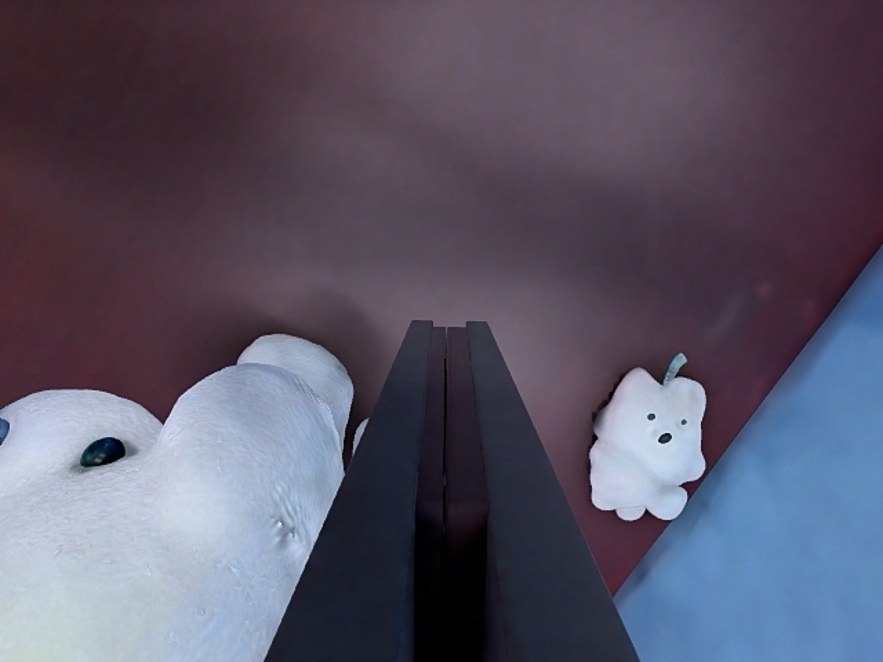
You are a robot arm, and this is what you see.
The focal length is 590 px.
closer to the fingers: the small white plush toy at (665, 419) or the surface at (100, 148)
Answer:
small white plush toy at (665, 419)
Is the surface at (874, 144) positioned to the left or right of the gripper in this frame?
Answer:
right
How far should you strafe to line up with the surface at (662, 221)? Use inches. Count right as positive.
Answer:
4.2
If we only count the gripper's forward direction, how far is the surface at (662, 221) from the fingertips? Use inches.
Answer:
8.0
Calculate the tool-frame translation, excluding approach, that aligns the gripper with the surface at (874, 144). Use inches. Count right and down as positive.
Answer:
[8.0, -1.9]
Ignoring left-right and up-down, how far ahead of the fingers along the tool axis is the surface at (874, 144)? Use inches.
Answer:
8.1
